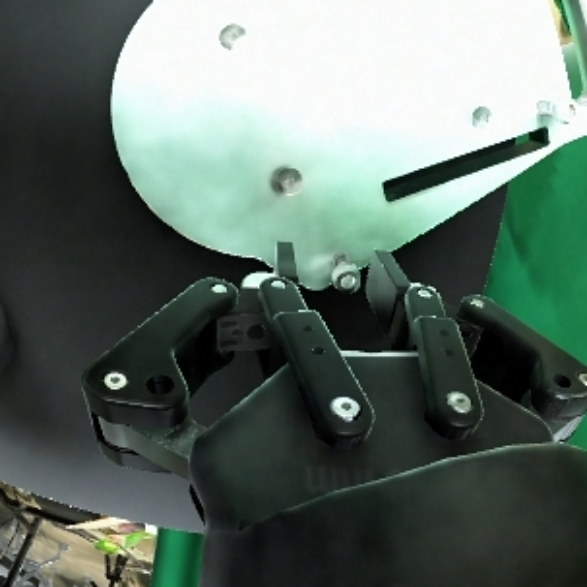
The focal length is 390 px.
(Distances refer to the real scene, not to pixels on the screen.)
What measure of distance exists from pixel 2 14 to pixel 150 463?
9.46 inches

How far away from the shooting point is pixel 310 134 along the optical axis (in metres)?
0.160

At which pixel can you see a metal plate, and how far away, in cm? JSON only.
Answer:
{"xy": [214, 88], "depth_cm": 14.8}

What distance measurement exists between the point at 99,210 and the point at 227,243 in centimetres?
8.0

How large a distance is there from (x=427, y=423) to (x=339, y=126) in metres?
0.129

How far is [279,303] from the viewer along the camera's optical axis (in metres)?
0.112

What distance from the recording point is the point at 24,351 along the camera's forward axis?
24.6 cm

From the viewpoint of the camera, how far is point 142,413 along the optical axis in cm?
7.4

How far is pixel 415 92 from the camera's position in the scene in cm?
15.1

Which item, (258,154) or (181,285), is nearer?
(258,154)

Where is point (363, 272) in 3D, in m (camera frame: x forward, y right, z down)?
(0.217, 0.039, -0.012)

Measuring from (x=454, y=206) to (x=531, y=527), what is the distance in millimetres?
171

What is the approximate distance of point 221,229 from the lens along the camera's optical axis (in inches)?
7.10

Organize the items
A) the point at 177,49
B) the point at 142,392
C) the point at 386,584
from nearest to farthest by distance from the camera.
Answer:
the point at 386,584 < the point at 142,392 < the point at 177,49

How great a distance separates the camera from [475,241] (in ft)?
0.691

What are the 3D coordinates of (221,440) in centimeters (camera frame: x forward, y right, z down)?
(7.1, -1.3, 2.9)

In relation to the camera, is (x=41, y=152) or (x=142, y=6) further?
(x=41, y=152)

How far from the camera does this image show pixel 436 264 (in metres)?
0.217
